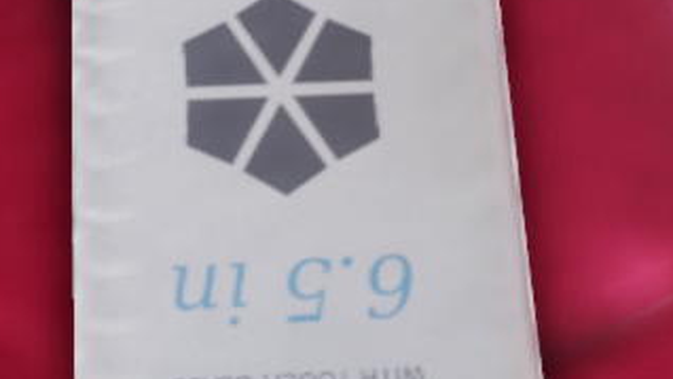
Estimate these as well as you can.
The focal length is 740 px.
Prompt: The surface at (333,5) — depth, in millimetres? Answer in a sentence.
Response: The z-distance from the camera to the surface at (333,5) is 145 mm.

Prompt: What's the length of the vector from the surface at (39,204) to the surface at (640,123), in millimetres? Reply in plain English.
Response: Straight-line distance, the surface at (39,204) to the surface at (640,123): 118 mm.

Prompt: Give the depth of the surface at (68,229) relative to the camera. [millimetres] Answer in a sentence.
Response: In camera coordinates, the surface at (68,229) has a depth of 148 mm.

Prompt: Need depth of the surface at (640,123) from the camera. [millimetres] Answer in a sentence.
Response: In camera coordinates, the surface at (640,123) has a depth of 143 mm.

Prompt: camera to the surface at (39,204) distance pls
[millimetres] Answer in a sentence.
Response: Seen from the camera, the surface at (39,204) lies at a depth of 149 mm.

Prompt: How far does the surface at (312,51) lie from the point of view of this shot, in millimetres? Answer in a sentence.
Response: The depth of the surface at (312,51) is 143 mm.

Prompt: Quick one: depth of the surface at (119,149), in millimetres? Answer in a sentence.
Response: The z-distance from the camera to the surface at (119,149) is 142 mm.

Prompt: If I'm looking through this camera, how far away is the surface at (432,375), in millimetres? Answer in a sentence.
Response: The surface at (432,375) has a depth from the camera of 130 mm.

